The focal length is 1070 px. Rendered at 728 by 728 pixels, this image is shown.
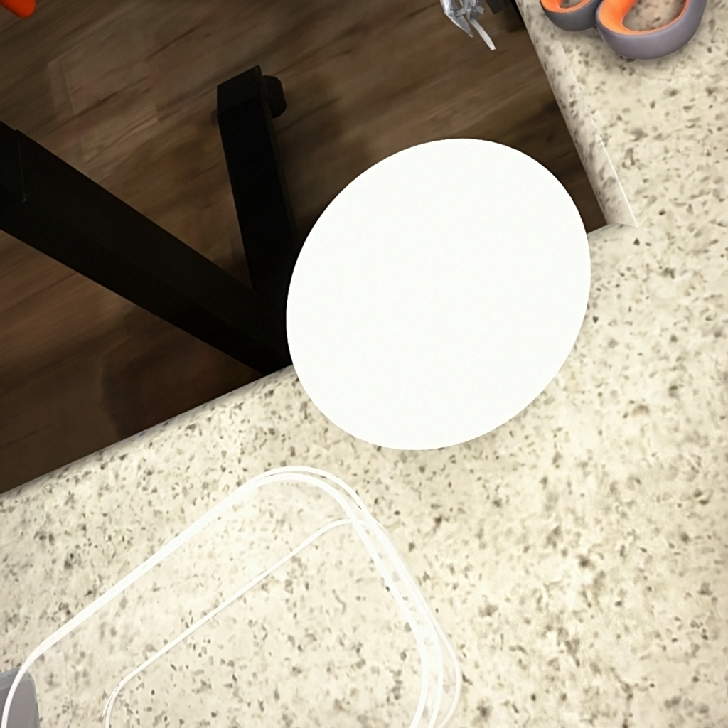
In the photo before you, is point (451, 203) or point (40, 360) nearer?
point (451, 203)

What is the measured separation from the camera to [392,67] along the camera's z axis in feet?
5.328

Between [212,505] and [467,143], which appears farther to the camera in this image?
[212,505]

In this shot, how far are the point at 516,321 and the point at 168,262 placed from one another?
2.508 ft

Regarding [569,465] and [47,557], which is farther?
[47,557]

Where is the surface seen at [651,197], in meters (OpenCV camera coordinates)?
(0.122, -0.071, 0.455)

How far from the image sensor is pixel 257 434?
509 millimetres

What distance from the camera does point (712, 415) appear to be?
418 millimetres

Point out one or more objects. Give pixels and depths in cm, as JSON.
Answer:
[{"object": "white round dish", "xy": [455, 271], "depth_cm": 47.4}, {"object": "grey cloth", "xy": [455, 15], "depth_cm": 68.0}]

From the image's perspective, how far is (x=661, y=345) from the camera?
0.435 m

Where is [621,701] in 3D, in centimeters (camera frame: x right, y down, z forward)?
(9.7, 12.7, 40.3)

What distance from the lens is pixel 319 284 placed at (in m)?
0.457

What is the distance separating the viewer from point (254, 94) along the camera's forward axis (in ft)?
5.307

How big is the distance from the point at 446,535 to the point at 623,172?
0.175 meters

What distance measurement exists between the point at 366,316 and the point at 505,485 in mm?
95

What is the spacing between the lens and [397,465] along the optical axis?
0.472 m

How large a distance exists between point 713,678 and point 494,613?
8.7 centimetres

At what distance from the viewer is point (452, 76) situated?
1.570m
